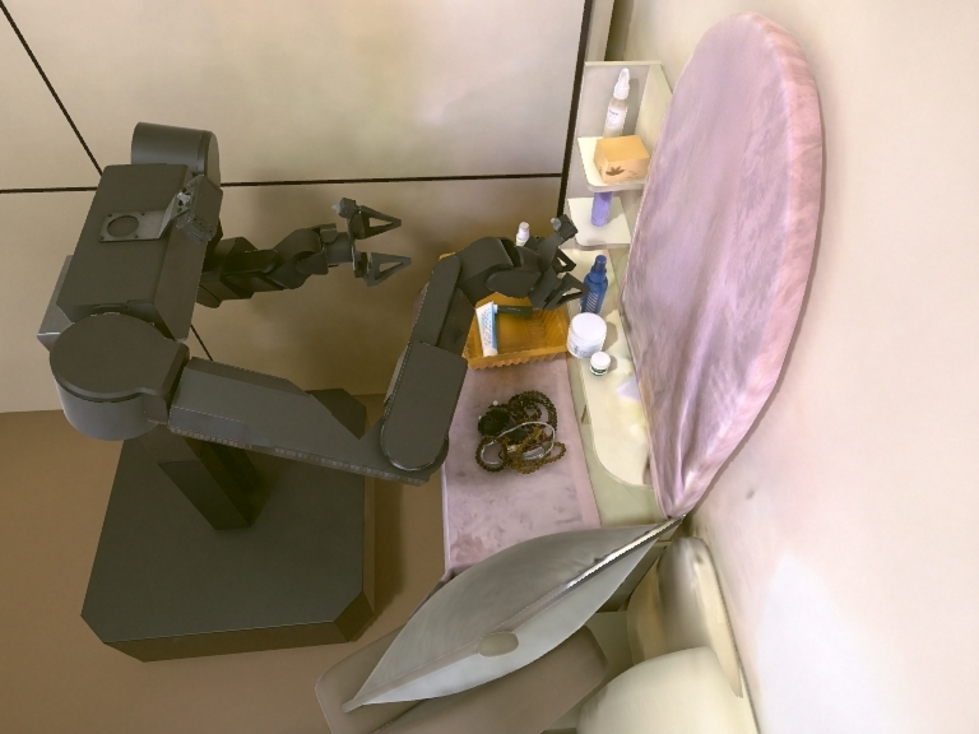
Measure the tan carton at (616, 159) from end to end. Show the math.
Real span ≈ 8.2 cm
Opposite edges: (594, 162), (648, 155)
Apparent span = √((648 - 594)² + (162 - 155)²) = 54 px
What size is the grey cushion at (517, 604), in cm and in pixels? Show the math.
Real span ≈ 53.3 cm
Opposite edges: (341, 710), (650, 525)
Apparent span = √((650 - 341)² + (710 - 525)²) = 360 px
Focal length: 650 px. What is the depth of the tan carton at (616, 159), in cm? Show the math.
Depth = focal length × real span / apparent span = 650 × 8.2 / 54 = 98.7 cm
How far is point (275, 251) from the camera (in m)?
1.160
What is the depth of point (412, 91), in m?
1.201
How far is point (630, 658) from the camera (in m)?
1.219
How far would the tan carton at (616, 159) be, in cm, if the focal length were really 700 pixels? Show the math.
Depth = focal length × real span / apparent span = 700 × 8.2 / 54 = 106.3 cm
